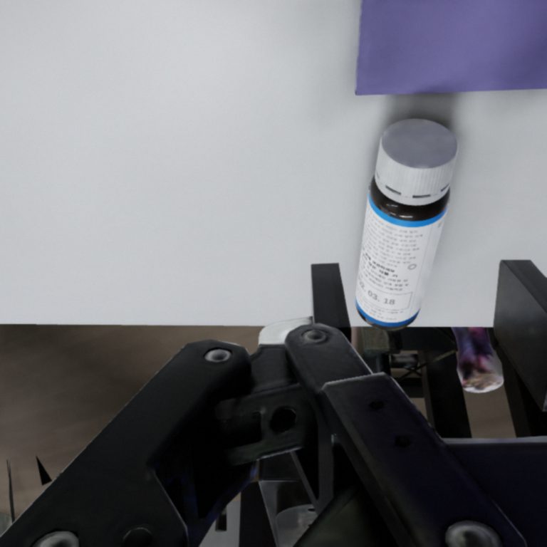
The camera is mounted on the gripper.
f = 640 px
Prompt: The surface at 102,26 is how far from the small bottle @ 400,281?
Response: 11.5 cm.

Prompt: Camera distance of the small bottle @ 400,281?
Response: 20.5 cm.

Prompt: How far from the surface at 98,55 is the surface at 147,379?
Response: 176.6 cm.

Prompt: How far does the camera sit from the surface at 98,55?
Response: 16.8 cm.

